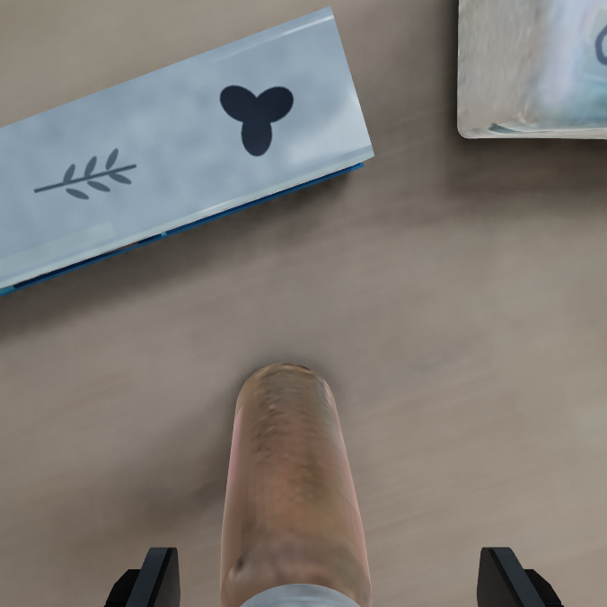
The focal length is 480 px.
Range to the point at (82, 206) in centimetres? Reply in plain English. The camera sees the point at (82, 206) at a depth of 14.5 centimetres.
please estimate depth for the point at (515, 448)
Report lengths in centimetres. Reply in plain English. Relative to the camera, the point at (515, 448) sits at a depth of 27.0 centimetres.
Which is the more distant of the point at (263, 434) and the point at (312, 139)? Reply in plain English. Of the point at (263, 434) and the point at (312, 139), the one farther from the camera is the point at (263, 434).
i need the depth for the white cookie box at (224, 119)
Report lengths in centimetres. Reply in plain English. From the lens, the white cookie box at (224, 119) is about 14.1 centimetres away.
